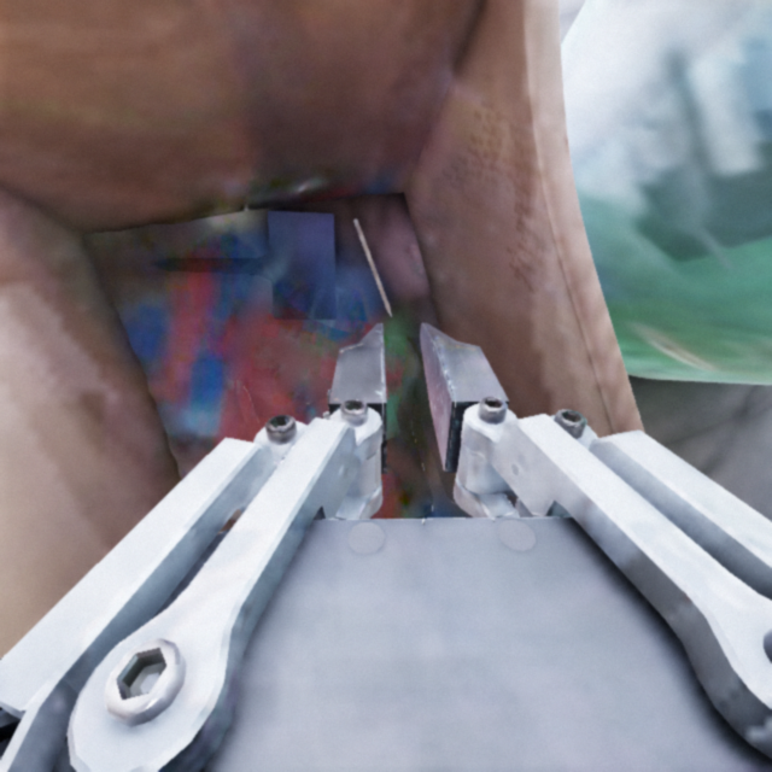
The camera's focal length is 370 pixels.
the dark blue panel at (302, 240) left-right offset from the fingertips - Left by 5 centimetres
forward reach from the jaw tips to point (602, 188) - 5 centimetres
end effector to the dark blue panel at (302, 240) axial - 11 centimetres
